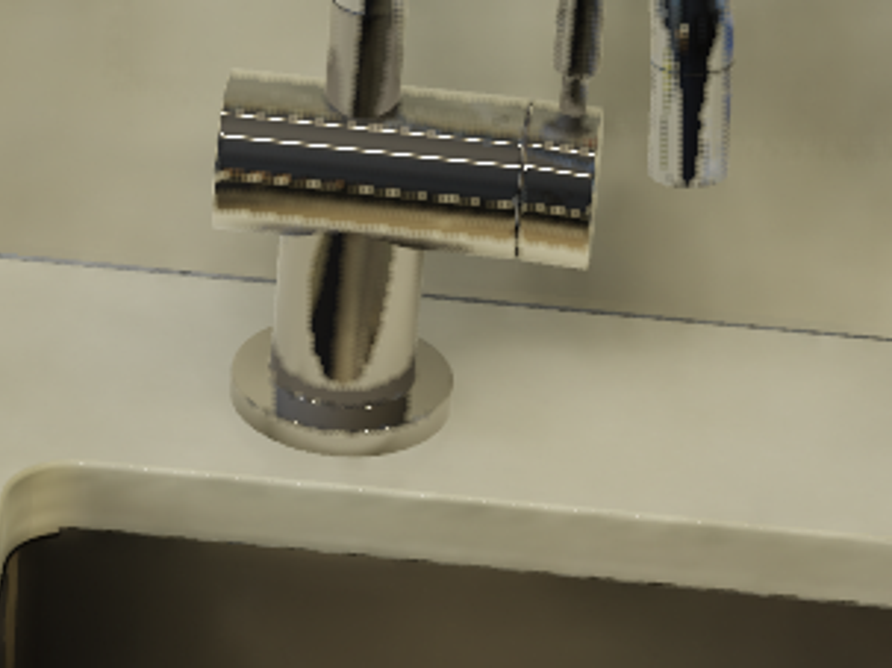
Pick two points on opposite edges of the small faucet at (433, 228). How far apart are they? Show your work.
True size ≈ 9.1 cm
Endpoints: (214, 228), (594, 228)
Size in the image = 594 - 214 = 380 px
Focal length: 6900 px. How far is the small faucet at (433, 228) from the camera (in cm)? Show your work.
Depth = focal length × true size / size in the image = 6900 × 9.1 / 380 = 165.2 cm
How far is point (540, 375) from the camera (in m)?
1.69
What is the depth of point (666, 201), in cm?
168.9
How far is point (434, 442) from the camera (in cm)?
165.9
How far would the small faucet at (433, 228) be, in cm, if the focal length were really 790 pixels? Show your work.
Depth = focal length × true size / size in the image = 790 × 9.1 / 380 = 18.9 cm
